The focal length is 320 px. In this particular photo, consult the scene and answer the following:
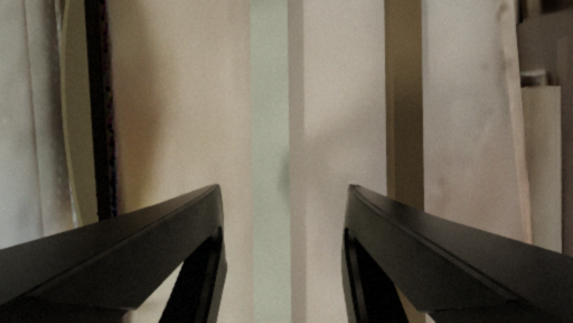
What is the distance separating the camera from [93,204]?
0.385 feet

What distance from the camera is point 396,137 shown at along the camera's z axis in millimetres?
120

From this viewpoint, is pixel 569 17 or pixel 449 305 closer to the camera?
pixel 449 305

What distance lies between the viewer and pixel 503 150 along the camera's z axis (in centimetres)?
13.1

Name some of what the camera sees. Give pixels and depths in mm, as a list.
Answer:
- saw blade [81, 53]: 116 mm
- brown thin wooden strip [409, 164]: 120 mm
- pale green thin strip [271, 48]: 119 mm

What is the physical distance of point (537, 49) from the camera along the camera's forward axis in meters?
0.24

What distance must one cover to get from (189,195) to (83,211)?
66 millimetres

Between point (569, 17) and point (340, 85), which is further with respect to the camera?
point (569, 17)

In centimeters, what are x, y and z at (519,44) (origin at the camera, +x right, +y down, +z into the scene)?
(17.8, -8.9, 24.2)

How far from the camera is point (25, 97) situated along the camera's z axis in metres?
0.12

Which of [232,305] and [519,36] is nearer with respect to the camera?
[232,305]

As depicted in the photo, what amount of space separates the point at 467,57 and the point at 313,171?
0.08m

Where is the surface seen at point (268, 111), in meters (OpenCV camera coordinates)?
(-0.007, -0.019, 0.119)

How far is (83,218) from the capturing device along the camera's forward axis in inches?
4.37

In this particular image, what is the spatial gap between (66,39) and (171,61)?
3.5 centimetres

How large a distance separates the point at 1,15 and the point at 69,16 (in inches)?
1.12

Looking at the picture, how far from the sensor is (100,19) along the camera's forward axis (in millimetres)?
129

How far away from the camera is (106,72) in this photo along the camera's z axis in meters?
0.13
